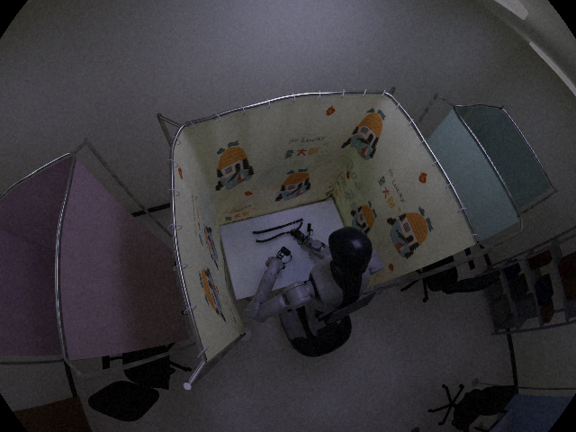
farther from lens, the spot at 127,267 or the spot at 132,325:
The spot at 127,267
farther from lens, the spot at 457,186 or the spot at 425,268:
The spot at 425,268
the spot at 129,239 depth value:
115.8 cm
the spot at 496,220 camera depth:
98.3 cm
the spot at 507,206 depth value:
89.3 cm
